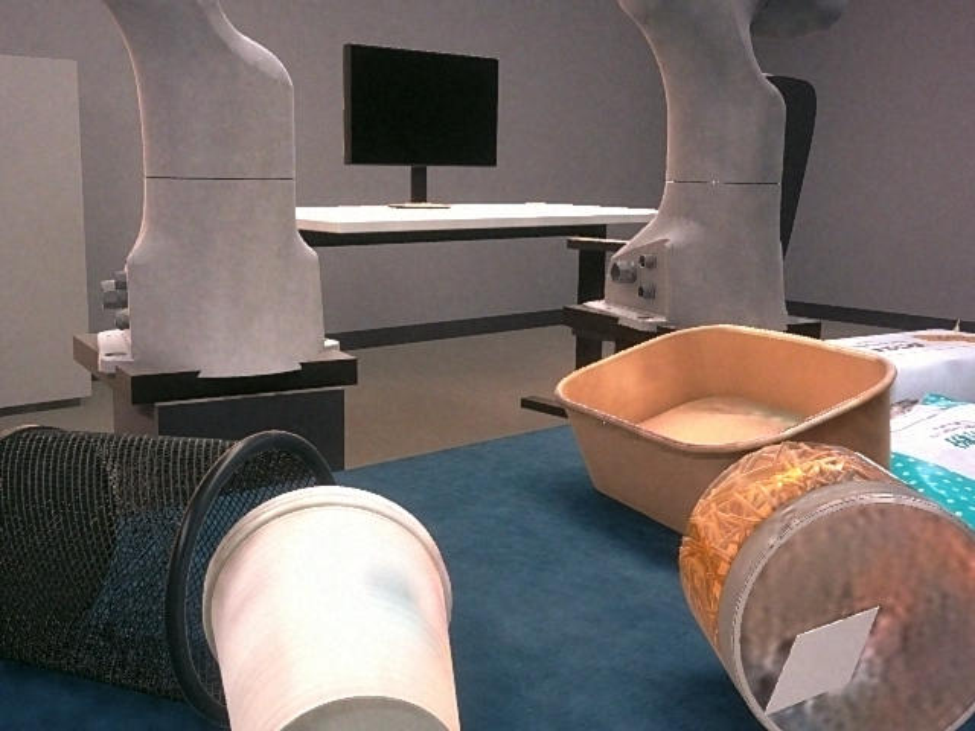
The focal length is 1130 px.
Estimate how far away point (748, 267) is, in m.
1.058
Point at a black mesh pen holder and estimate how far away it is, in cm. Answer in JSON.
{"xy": [69, 564], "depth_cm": 39.6}
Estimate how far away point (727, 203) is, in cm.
104.9
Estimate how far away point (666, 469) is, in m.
0.507
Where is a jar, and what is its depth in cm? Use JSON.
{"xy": [713, 544], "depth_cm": 34.4}
